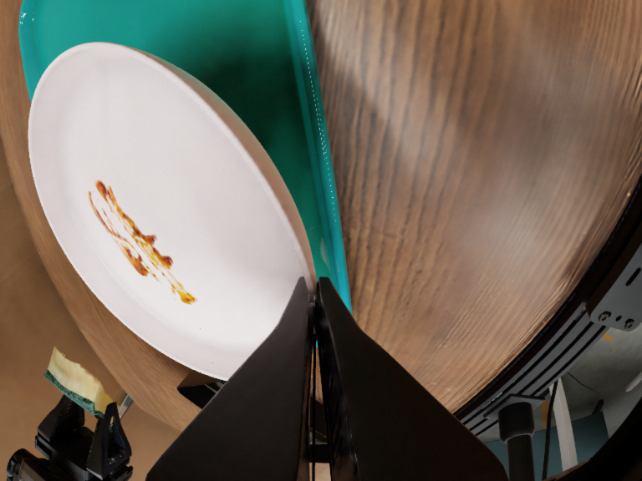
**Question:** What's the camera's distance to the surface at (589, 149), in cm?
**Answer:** 11.9 centimeters.

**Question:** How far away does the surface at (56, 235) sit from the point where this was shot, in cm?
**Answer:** 14.0 centimeters.

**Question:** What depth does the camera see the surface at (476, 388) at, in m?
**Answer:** 0.262 meters.

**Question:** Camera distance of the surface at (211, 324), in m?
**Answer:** 0.159 meters.

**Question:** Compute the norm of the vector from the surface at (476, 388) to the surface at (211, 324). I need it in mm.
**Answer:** 277 millimeters.

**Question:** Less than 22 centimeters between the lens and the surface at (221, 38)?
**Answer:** Yes.

